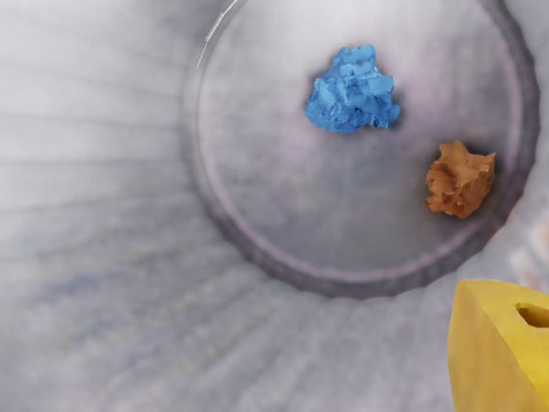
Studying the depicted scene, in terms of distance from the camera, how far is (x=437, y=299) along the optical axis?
1.087 ft

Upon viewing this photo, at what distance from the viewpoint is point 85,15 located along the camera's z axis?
1.026 ft

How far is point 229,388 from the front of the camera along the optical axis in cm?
26.0

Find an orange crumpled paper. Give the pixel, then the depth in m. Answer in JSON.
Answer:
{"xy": [454, 182], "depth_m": 0.358}

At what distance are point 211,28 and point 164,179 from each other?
0.092 metres

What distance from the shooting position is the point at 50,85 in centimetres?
30.3

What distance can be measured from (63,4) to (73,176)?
2.77 inches

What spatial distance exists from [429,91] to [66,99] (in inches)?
7.18

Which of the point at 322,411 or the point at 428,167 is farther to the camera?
the point at 428,167

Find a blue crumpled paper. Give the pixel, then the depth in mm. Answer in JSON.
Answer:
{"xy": [333, 99], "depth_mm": 367}

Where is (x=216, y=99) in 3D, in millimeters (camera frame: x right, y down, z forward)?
(-32, -60, 413)

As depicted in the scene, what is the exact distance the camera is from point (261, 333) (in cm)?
32.4

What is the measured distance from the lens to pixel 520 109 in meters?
0.367

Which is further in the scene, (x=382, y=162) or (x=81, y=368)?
(x=382, y=162)

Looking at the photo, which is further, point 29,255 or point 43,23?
point 43,23

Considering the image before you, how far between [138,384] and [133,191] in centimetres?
13.0

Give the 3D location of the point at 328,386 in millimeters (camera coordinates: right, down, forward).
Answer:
(19, 64, 259)

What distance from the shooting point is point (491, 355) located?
0.074m

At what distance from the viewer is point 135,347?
0.881ft
